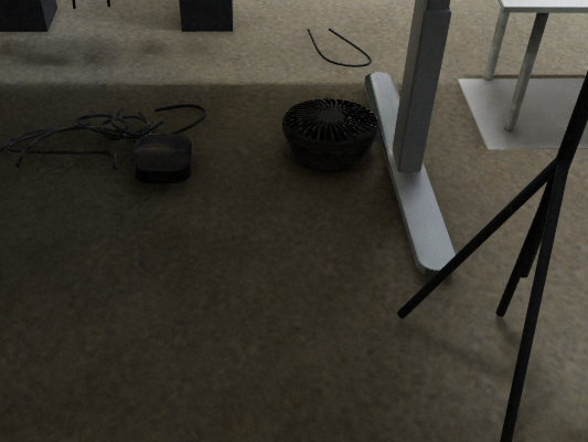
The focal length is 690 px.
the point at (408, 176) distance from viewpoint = 1.42 m.
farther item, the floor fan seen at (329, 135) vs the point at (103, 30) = The point at (103, 30).
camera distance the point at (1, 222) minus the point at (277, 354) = 0.21 m.
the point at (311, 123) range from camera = 1.45 m.
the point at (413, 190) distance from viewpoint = 1.39 m.
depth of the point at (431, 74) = 1.27 m.
